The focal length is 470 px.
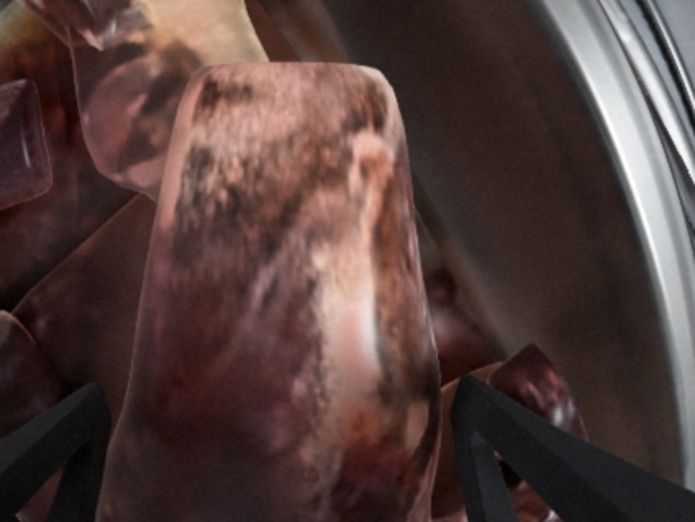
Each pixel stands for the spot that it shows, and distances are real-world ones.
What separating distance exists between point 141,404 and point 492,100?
0.119m

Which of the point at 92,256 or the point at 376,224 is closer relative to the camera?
the point at 376,224

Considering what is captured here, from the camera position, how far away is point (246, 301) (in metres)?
0.100

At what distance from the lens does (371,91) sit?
4.15 inches

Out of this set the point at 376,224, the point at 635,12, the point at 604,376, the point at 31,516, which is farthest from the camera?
the point at 635,12

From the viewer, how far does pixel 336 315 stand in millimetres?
102

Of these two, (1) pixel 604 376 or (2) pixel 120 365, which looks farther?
(2) pixel 120 365

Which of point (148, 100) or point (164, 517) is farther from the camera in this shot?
point (148, 100)

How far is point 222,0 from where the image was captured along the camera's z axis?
0.468ft

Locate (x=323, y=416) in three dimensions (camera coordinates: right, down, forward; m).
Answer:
(-0.005, 0.035, 0.103)

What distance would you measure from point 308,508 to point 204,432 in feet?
0.113

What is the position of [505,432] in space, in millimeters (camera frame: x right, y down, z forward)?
(33, 34, 88)

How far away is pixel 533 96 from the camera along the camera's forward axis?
10.0 centimetres

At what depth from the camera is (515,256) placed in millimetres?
164

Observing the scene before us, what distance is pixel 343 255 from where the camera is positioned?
0.335ft

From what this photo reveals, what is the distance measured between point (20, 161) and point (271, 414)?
160 mm

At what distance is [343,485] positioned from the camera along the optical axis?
10.9 centimetres

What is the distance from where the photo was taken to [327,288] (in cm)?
10.1

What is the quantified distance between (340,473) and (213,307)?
5.1 cm

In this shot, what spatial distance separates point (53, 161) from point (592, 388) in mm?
259

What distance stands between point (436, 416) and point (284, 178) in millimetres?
72

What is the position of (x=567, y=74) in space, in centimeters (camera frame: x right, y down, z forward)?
(4.6, -3.7, 8.5)

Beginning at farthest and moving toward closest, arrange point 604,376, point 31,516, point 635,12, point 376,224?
point 635,12
point 31,516
point 604,376
point 376,224
